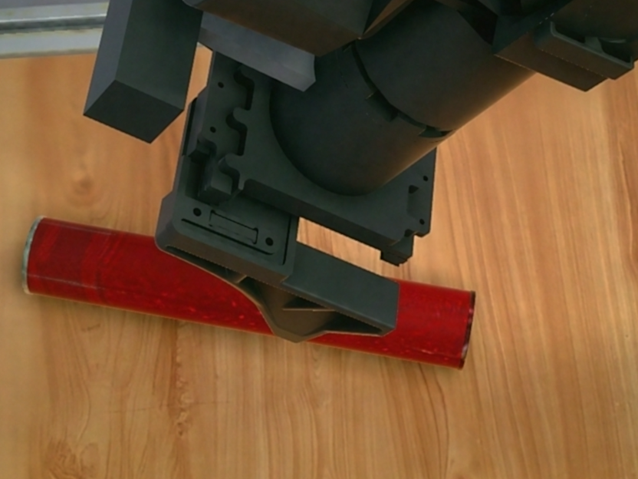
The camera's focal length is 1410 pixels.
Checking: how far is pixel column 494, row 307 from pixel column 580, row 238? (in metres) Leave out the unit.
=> 0.062
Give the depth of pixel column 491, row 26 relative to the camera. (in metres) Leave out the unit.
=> 0.439
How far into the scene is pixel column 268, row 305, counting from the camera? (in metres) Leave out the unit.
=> 0.574
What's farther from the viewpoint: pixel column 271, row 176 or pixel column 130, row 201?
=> pixel column 130, row 201
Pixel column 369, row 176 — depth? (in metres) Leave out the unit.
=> 0.506
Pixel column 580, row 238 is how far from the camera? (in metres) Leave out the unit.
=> 0.748
